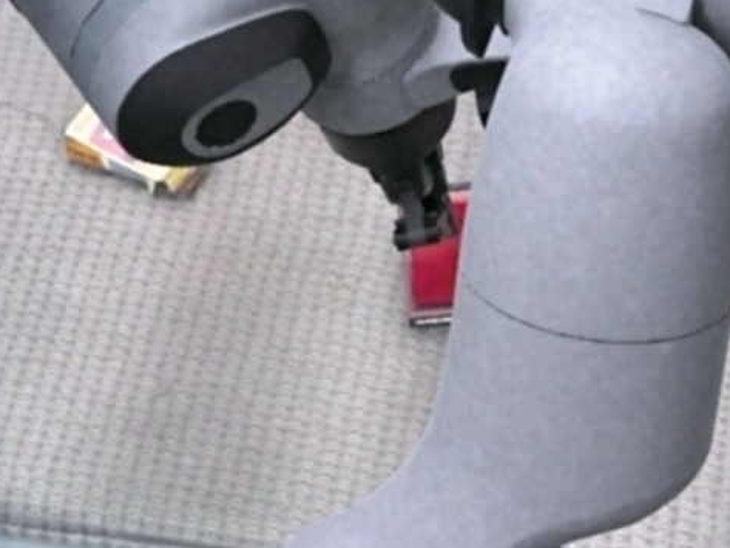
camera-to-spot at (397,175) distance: 4.9 ft
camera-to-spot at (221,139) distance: 4.5 ft
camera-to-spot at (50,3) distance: 4.5 ft
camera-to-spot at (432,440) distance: 3.7 ft
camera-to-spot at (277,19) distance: 4.4 ft
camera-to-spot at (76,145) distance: 5.7 ft
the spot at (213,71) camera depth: 4.4 ft
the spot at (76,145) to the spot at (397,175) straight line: 1.0 ft
